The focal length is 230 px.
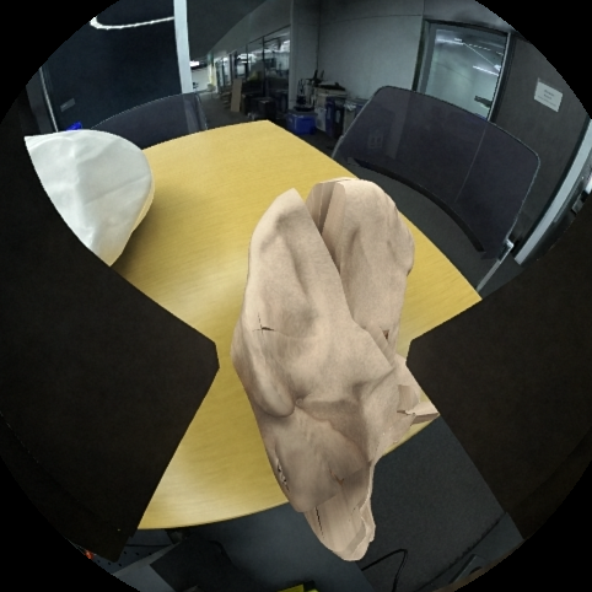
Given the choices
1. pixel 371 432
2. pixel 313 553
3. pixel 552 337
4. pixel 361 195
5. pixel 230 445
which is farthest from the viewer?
pixel 313 553

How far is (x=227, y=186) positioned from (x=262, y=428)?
1.268ft

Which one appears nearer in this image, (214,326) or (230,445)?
(230,445)

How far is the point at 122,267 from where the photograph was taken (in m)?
0.251

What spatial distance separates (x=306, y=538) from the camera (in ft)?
0.611

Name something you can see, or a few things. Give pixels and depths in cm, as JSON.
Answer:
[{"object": "beige-pink cloth", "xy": [315, 439], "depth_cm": 7.1}, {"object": "chair", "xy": [473, 152], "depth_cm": 35.8}]

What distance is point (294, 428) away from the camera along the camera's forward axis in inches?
2.75

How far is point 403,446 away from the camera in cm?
93.6

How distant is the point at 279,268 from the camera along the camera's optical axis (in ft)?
0.356

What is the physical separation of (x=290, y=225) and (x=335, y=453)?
4.16 inches

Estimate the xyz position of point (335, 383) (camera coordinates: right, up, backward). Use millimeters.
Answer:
(17, -39, -97)

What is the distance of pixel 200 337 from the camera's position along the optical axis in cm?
6.9

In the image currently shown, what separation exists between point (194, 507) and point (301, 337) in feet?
0.539

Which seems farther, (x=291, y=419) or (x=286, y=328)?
(x=286, y=328)

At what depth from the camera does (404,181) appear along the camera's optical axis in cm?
55.5

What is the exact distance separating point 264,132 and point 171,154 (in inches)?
10.89

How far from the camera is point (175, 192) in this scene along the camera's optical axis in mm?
357

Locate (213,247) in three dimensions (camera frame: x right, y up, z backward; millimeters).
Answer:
(-101, 59, -270)
